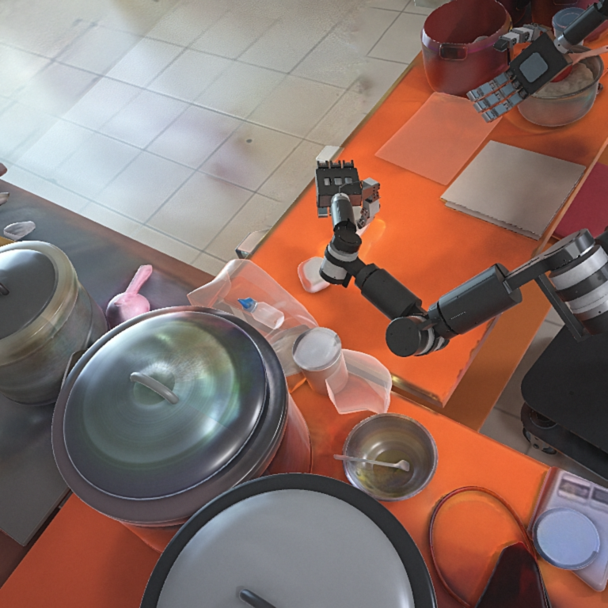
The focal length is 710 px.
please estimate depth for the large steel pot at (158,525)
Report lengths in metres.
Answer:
approx. 1.30 m
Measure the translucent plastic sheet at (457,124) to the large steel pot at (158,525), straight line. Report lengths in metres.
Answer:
approx. 1.42 m
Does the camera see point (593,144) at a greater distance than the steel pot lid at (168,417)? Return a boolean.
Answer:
true
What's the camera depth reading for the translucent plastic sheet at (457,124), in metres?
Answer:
approx. 2.10 m
